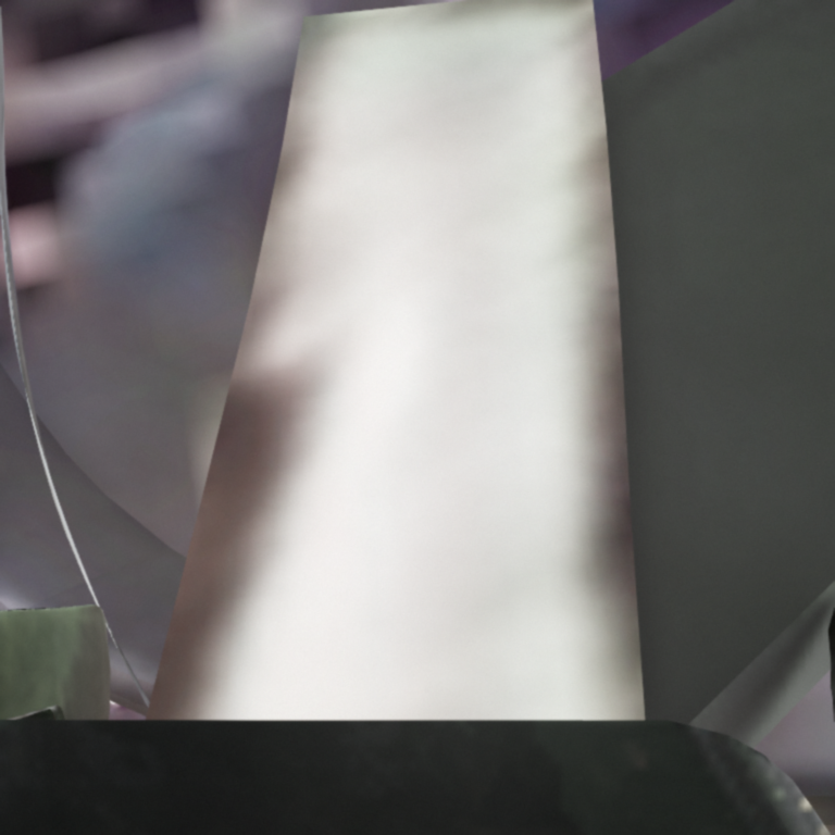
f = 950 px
[INFO] the spot at pixel 670,72 depth: 155 millimeters.
[INFO] the spot at pixel 696,184 lateral side relative to the gripper: Right.
[INFO] remaining stroke from the gripper tips to the spot at pixel 539,295: 13 millimeters.
[INFO] L/R of the spot at pixel 670,72 w.r.t. gripper: Right.
[INFO] TCP line-up move for the spot at pixel 539,295: 8 millimeters right; 39 millimeters up.
